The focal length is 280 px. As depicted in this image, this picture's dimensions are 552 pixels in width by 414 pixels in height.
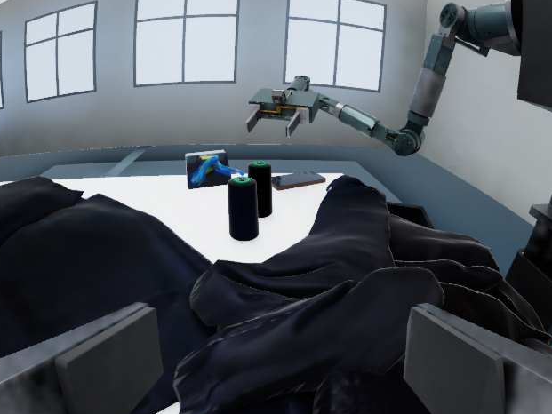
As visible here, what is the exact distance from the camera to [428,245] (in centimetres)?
37.9

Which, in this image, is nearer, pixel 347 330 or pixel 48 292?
pixel 347 330

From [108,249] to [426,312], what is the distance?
45.2 cm

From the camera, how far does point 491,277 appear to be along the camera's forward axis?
293mm

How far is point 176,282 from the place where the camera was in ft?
1.240

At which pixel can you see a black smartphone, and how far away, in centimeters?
[293,179], 77.3 centimeters

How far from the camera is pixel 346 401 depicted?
16.7cm

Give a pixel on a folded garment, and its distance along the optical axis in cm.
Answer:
(41, 197), 49.0 cm

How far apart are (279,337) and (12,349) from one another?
1.136 ft

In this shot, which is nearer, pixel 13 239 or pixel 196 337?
pixel 196 337

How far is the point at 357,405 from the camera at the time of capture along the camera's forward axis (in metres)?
0.164

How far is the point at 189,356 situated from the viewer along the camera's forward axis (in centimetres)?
21.0

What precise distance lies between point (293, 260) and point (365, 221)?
0.681 ft

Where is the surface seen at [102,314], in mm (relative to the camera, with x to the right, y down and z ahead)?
(-222, 139, 301)

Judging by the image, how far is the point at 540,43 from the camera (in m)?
0.249

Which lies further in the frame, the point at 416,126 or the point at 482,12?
the point at 416,126

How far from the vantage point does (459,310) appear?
249 mm

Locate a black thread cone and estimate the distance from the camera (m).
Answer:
(237, 218), 0.483 m

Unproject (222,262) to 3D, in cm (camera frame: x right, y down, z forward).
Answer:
(-6.3, 6.6, 32.8)

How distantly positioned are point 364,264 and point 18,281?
1.656ft
